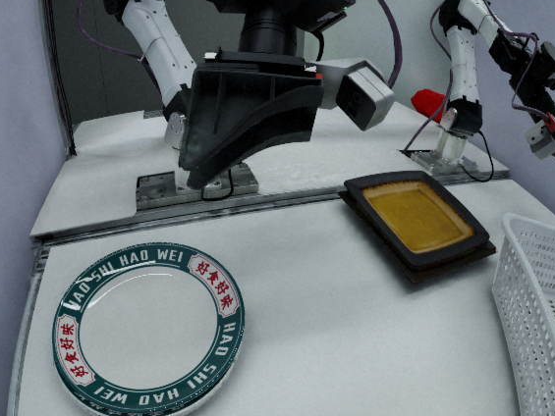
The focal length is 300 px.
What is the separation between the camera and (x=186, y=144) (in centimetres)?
21.3

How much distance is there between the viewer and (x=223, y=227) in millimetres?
437

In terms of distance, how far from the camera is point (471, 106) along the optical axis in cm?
57.8

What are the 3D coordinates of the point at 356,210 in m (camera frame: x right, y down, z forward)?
(0.119, 0.003, 0.451)

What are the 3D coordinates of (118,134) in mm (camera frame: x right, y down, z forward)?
(-421, -206, 725)

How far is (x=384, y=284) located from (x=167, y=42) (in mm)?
451

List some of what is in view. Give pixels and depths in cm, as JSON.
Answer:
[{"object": "yellow brown square plate", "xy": [408, 221], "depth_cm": 45.2}, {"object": "white round plate", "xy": [159, 340], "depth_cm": 25.8}]

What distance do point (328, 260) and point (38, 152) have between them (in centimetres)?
55.0

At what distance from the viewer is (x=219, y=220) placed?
0.450 m

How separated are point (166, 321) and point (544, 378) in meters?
0.389

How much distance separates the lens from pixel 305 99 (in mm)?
225

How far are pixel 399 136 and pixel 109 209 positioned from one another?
2.510ft

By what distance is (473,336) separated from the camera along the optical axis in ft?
0.987

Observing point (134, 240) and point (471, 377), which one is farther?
point (134, 240)

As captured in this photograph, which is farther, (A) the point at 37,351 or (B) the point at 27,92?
(B) the point at 27,92

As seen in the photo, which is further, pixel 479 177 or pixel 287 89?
pixel 479 177

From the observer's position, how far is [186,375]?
229mm

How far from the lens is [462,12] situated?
1.696ft
